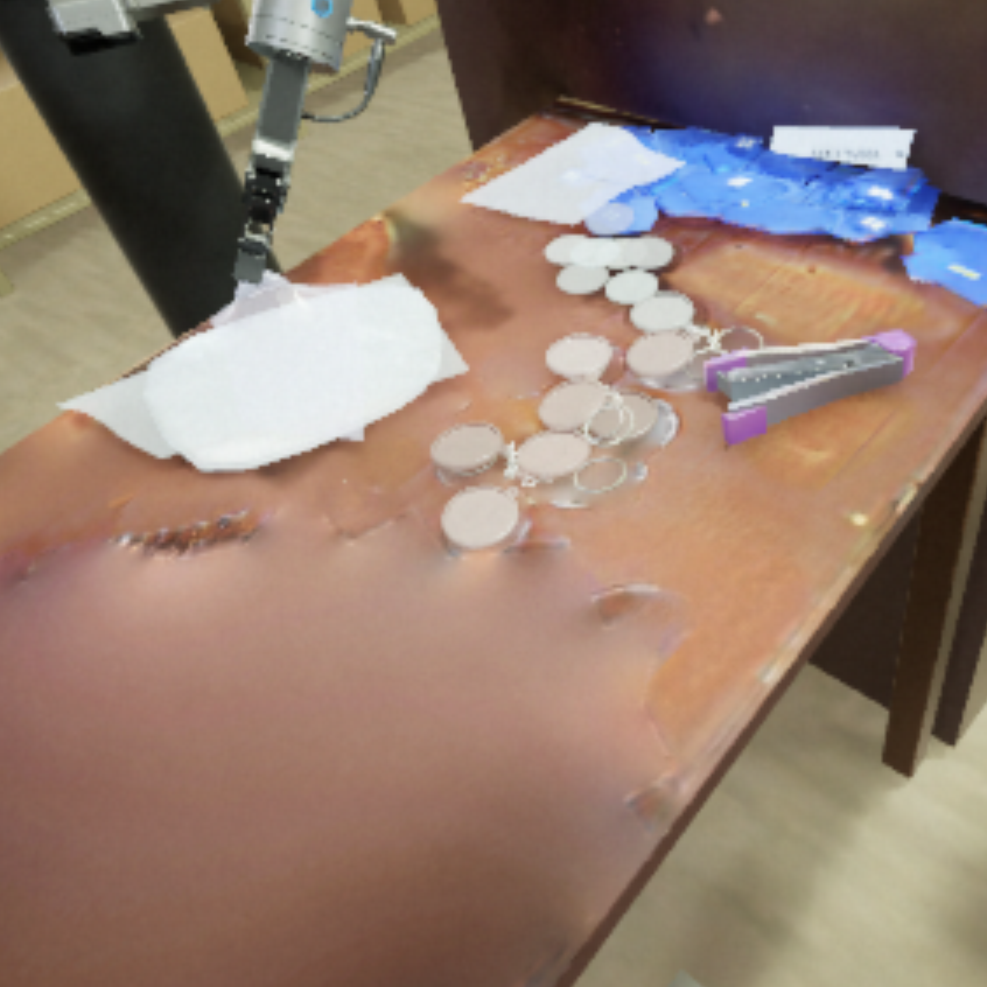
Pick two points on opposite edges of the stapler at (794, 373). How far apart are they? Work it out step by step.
Actual span ≈ 10.9 cm
Edges: (729, 398), (905, 332)
Span in the image = sqrt((905 - 729)^2 + (398 - 332)^2) = 188 px
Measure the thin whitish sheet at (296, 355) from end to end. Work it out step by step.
Actual span ≈ 9.1 cm
Edges: (224, 355), (359, 355)
Span in the image = 359 - 224 = 135 px
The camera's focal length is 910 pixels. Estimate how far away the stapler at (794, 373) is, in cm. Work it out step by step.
Distance from the camera = focal length * actual span / span in the image = 910 * 10.9 / 188 = 52.8 cm
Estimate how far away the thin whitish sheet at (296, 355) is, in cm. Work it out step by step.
Distance from the camera = focal length * actual span / span in the image = 910 * 9.1 / 135 = 61.3 cm
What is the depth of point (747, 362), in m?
0.54
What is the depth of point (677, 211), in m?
0.69
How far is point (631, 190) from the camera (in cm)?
72.0
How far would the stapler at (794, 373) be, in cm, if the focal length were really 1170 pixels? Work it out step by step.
Distance from the camera = focal length * actual span / span in the image = 1170 * 10.9 / 188 = 67.8 cm
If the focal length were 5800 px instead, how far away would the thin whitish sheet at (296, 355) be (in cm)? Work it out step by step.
Distance from the camera = focal length * actual span / span in the image = 5800 * 9.1 / 135 = 391.0 cm
